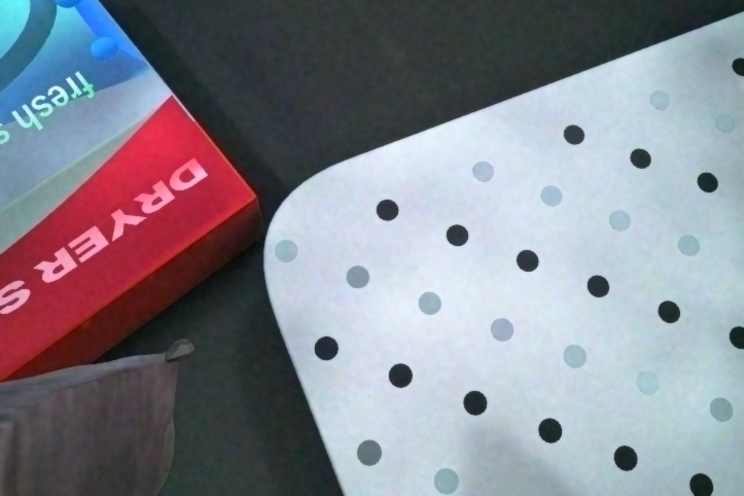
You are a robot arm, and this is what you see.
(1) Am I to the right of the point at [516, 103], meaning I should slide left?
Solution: No
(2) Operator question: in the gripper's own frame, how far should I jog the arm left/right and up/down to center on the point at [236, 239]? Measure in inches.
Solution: Left: 1.8 in, down: 0.9 in
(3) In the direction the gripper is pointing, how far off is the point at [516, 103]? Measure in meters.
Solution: 0.115 m
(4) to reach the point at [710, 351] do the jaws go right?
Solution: Yes
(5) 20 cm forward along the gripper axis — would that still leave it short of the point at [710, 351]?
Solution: No
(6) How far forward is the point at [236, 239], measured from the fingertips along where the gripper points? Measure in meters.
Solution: 0.108 m
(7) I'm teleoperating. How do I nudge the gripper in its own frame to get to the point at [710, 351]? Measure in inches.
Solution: Right: 2.3 in, down: 1.6 in, forward: 3.4 in
